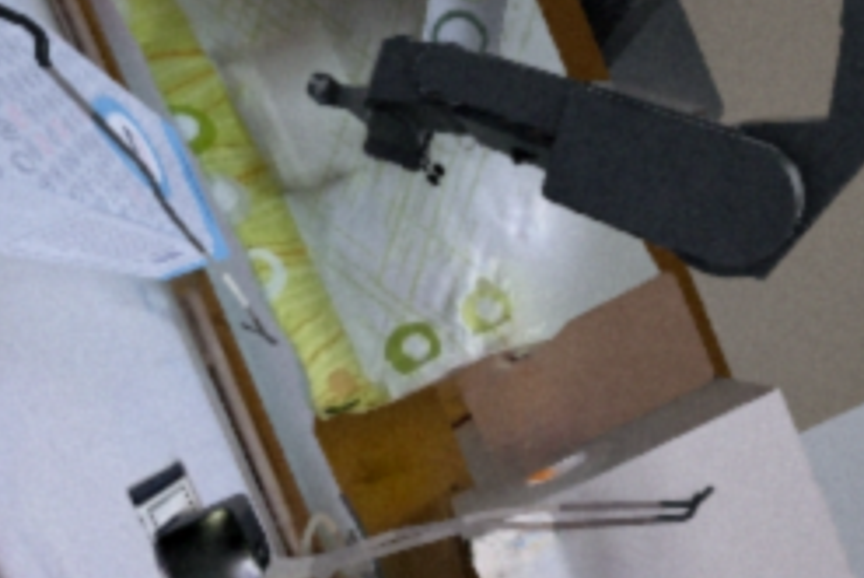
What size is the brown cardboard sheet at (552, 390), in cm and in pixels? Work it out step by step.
Physical span ≈ 35.2 cm
Edges: (455, 437), (695, 323)
Span in pixels = √((695 - 455)² + (437 - 323)²) = 266 px
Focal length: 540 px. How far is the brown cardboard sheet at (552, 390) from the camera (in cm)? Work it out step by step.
Distance from the camera = focal length × physical span / span in pixels = 540 × 35.2 / 266 = 71.5 cm
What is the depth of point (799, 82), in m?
1.552
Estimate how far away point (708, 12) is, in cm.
152.1
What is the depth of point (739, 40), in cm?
153.2
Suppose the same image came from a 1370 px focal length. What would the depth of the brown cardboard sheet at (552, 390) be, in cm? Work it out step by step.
Distance from the camera = focal length × physical span / span in pixels = 1370 × 35.2 / 266 = 181.3 cm
